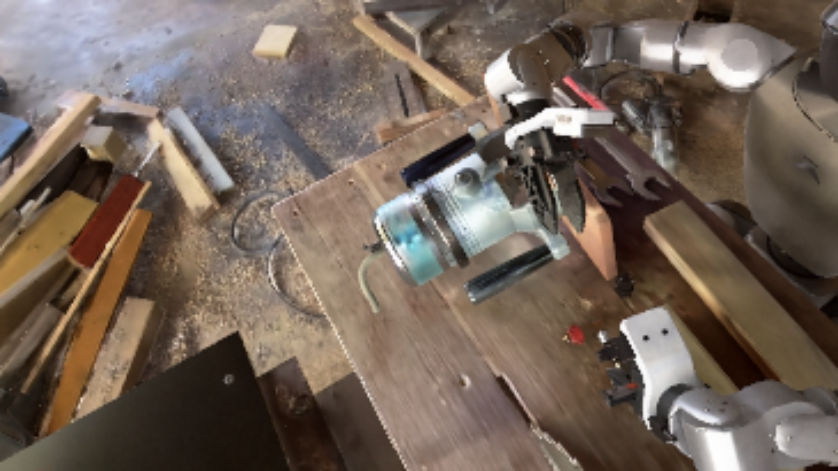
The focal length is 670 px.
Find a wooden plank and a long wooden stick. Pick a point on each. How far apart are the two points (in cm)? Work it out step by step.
Wooden plank: at (790, 366), depth ≈ 73.1 cm
Long wooden stick: at (451, 88), depth ≈ 222.1 cm
Gap in the image plane ≈ 47.0 cm
Depth gap = 222.1 - 73.1 = 149.0 cm
Distance = sqrt(gap in the image plane^2 + depth gap^2) = sqrt(47.0^2 + 149.0^2) = 156.2 cm
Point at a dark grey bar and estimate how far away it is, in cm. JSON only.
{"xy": [320, 171], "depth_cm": 209.3}
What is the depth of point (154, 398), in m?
0.88
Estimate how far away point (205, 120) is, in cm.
235.0
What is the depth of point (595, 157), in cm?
98.0
